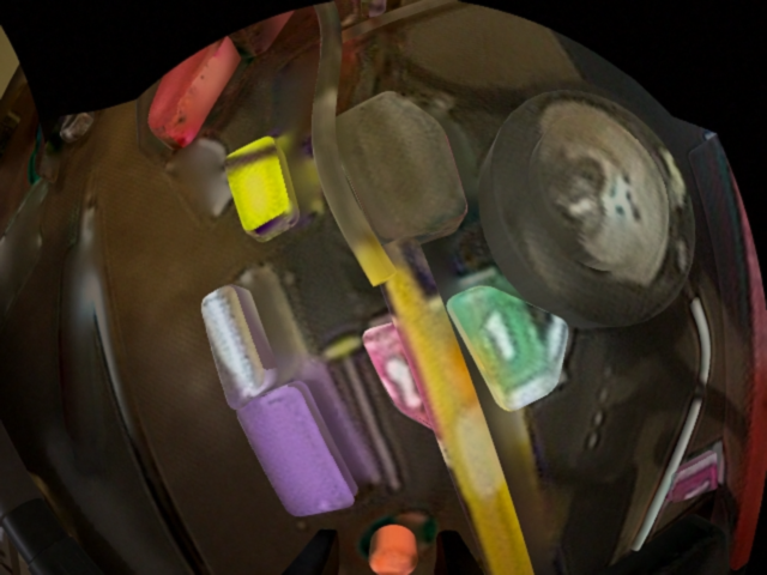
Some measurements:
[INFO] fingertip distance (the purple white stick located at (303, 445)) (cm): 3.8
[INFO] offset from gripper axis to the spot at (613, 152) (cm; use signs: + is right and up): (5.7, 10.5)
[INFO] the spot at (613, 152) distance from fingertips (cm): 12.0
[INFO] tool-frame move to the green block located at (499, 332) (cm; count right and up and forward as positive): (2.7, 5.8, 1.6)
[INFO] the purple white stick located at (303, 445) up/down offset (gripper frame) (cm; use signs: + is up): 3.1
